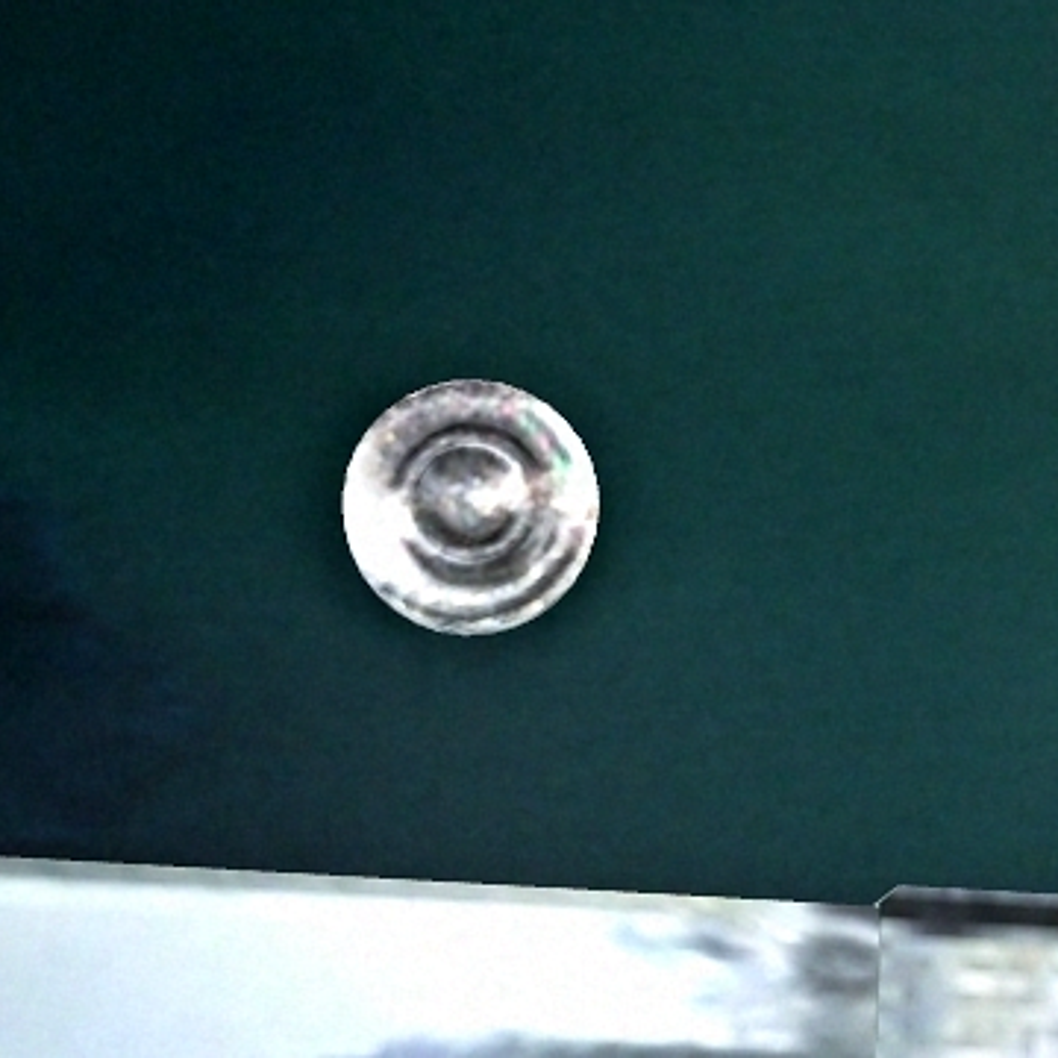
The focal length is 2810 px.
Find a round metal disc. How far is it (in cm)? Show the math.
Pixel: (468, 480)
Endpoints: (471, 379), (471, 634)
Apparent size = 634 - 379 = 255 px
Actual size ≈ 3.6 cm
Depth = focal length × actual size / apparent size = 2810 × 3.6 / 255 = 39.7 cm
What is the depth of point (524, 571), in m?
0.39
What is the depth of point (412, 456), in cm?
38.8
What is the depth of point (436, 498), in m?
0.39
